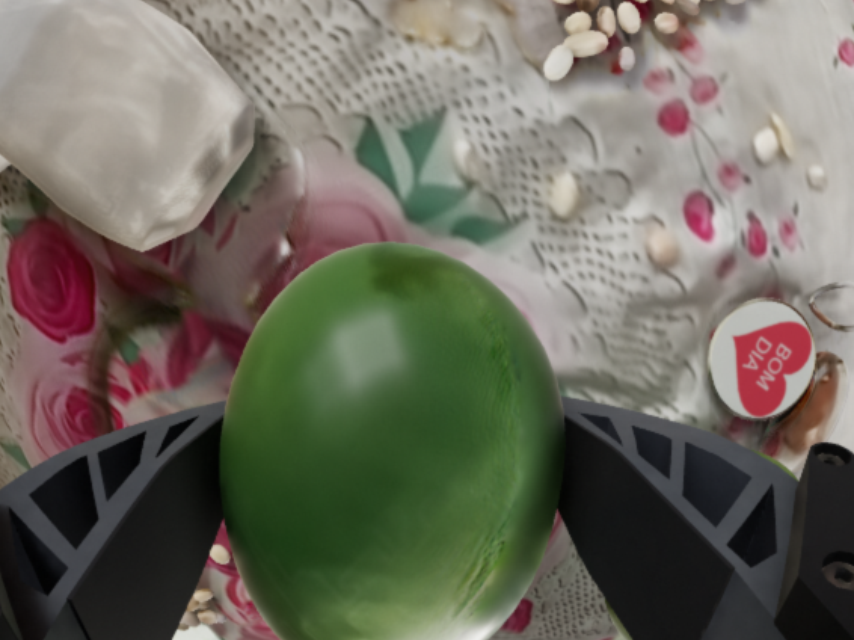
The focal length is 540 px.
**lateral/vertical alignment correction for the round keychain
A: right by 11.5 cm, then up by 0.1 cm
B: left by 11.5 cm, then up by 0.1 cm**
A

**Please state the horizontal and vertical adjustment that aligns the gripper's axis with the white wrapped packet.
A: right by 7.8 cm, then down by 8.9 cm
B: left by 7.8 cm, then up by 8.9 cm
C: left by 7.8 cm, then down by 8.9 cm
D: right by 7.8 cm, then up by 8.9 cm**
B

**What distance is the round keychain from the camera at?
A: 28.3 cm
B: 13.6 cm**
B

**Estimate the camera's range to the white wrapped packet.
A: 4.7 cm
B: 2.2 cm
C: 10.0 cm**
C

